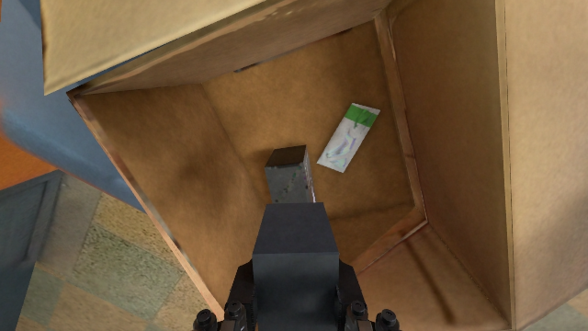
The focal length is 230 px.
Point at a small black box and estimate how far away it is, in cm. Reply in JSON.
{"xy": [279, 270], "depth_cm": 12.2}
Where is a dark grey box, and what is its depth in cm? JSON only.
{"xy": [280, 176], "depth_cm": 40.0}
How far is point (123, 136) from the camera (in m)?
0.240
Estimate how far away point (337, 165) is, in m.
0.470
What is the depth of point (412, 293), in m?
0.325
